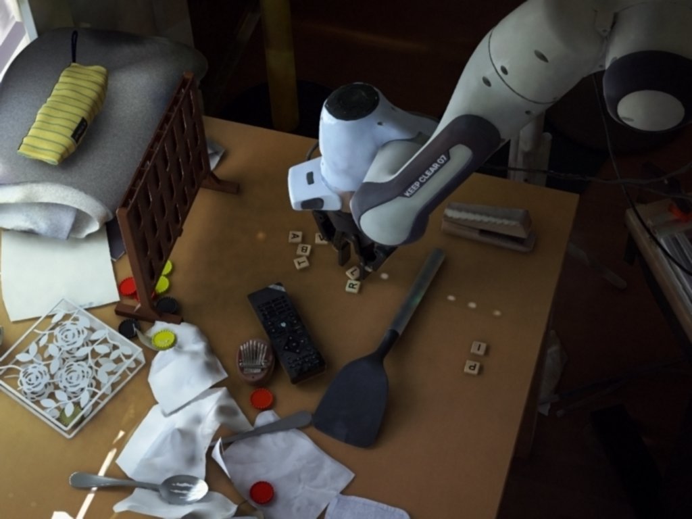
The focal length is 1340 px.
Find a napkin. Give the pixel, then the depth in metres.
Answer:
[178,440], 1.758 metres

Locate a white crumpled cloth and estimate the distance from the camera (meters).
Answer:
(175, 362), 1.848 meters

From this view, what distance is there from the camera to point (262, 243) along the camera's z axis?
201.2cm

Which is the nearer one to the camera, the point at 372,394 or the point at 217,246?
the point at 372,394

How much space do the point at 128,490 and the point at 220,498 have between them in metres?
0.125

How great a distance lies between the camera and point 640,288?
2849 millimetres

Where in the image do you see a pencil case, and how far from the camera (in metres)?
(81, 88), 2.013 metres

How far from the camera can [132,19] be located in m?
2.648

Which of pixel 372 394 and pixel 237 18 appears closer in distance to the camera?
pixel 372 394

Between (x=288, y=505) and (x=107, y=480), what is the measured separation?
0.796ft

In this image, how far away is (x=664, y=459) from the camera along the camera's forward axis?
2.604m

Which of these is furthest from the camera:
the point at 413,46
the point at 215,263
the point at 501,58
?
the point at 413,46

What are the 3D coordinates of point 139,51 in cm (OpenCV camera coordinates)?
(-33.0, -33.3, 214.9)

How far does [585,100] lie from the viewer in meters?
3.112

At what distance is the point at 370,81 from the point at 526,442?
1.068 m

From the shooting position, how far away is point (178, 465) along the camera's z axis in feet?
5.807

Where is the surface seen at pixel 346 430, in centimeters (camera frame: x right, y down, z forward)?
(0.0, 23.0, 180.9)

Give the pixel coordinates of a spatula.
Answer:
[361,405]

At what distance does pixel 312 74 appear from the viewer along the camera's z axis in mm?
3256

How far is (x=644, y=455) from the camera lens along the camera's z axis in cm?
246.2

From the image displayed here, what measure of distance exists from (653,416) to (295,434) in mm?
1089
